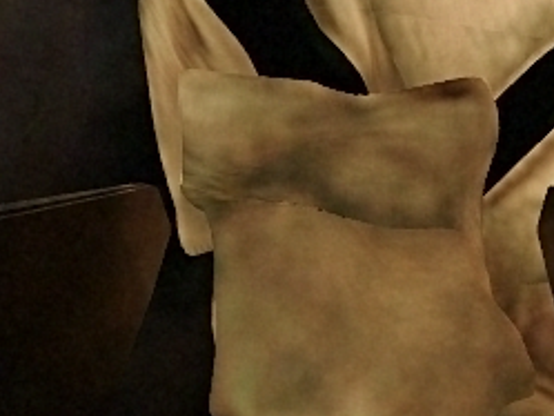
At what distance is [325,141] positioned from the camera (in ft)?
0.328

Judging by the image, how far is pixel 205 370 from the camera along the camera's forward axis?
125 mm

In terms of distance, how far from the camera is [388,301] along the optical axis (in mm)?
99

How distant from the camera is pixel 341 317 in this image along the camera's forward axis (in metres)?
0.098

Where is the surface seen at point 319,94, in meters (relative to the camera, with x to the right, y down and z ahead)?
(0.006, -0.017, 0.091)

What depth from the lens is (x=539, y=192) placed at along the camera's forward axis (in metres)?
0.125

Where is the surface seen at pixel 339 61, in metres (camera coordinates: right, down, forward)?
(0.014, -0.032, 0.131)

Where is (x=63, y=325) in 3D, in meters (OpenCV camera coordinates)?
(-0.024, 0.013, 0.079)

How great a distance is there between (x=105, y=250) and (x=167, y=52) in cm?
5.9

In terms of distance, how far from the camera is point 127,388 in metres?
0.116

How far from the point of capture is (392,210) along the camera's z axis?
0.110m

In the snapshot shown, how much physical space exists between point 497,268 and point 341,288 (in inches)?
1.82

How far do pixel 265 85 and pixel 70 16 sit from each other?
0.239 feet

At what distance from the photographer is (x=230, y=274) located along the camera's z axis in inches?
4.04

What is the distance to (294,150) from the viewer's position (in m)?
0.101
